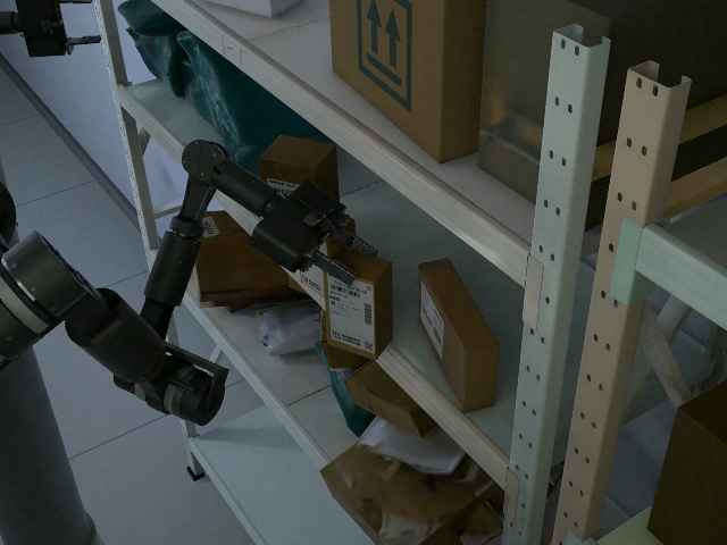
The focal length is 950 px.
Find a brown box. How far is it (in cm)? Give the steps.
Pixel: (460, 363)
Endpoints: (422, 263), (494, 405)
Size in pixels = √((494 - 422)² + (405 - 263)²) = 159 px
Physical size ≈ 24.0 cm
Distance = focal length · physical size / size in pixels = 950 · 24.0 / 159 = 143.4 cm
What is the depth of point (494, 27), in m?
1.082
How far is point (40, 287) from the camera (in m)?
1.059
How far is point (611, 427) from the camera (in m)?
1.078
